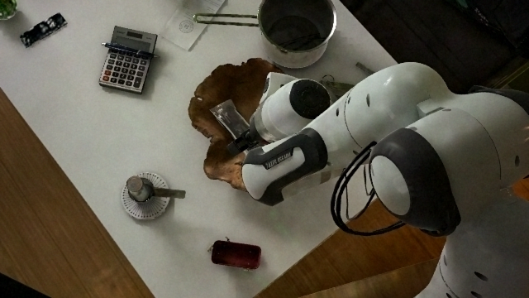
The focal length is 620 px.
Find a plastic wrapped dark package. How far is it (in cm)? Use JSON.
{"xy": [227, 117], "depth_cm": 134.8}
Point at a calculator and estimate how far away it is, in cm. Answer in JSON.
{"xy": [121, 66], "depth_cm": 141.3}
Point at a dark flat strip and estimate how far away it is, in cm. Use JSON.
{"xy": [30, 37], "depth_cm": 144.4}
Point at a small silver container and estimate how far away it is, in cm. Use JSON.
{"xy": [152, 189], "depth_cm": 133.4}
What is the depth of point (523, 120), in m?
0.67
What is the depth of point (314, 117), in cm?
98.9
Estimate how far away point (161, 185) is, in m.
1.34
